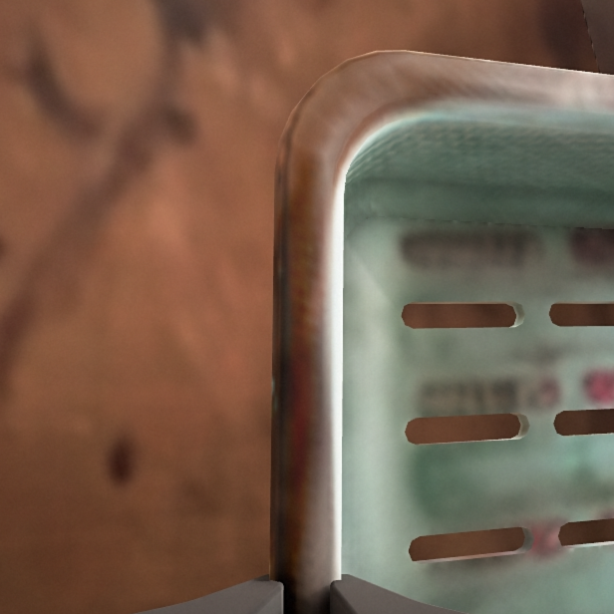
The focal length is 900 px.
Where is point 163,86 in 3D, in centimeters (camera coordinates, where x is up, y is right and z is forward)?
(4.2, -2.7, 17.4)

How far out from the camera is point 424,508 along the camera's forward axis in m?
0.125

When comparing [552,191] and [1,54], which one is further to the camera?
[1,54]

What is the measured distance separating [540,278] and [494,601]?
48 millimetres

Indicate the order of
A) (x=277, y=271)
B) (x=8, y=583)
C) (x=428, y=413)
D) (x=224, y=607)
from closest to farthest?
(x=224, y=607)
(x=277, y=271)
(x=428, y=413)
(x=8, y=583)

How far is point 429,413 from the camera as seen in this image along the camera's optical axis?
127 millimetres

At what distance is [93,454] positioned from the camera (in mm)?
164

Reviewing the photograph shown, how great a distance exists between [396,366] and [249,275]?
5.7 centimetres

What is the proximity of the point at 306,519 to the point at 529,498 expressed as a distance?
0.154 ft

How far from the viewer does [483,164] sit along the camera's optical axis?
0.122 metres

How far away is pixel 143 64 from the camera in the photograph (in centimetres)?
17.3

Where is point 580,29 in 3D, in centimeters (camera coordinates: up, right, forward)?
(6.3, 6.2, 20.4)

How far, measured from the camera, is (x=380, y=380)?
0.125 m

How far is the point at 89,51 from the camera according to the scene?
0.171 metres

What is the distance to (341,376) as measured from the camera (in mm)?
101

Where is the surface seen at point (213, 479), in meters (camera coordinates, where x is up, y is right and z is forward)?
(-0.033, -0.018, 0.170)

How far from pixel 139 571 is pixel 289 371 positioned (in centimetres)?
8.4

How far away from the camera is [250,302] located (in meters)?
0.175

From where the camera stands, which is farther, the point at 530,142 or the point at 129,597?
the point at 129,597

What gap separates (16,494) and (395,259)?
82mm

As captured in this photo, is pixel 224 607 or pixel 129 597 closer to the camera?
pixel 224 607

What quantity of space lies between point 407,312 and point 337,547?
92 millimetres

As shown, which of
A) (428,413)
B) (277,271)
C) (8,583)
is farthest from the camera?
(8,583)
